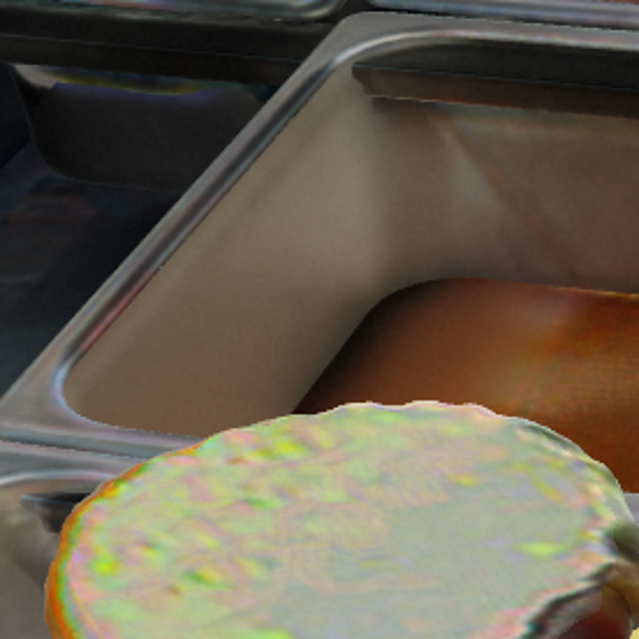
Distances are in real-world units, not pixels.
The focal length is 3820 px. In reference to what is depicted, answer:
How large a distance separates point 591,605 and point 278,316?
1.269 feet

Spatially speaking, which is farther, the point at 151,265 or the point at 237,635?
the point at 151,265

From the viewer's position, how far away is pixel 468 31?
1.39m

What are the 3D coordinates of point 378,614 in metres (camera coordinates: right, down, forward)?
(0.015, 0.075, 0.968)

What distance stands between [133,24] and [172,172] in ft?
0.27

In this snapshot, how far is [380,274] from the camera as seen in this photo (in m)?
1.42

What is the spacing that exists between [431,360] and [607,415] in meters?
0.08

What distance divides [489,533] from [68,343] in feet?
0.79

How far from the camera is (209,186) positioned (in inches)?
50.96

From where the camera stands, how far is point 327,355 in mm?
1380

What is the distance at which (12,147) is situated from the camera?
1762mm

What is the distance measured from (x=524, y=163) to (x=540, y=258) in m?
0.04

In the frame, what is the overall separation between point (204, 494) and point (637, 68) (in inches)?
15.37

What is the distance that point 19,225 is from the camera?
1.70m

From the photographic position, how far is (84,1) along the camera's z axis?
1.45 m

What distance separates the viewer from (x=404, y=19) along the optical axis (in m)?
1.40

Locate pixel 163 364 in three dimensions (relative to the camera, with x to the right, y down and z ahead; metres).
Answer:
(-0.051, 0.015, 1.249)

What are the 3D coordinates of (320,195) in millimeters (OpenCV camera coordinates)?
(0, -44, 1364)

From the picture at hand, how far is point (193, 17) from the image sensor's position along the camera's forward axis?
56.49 inches
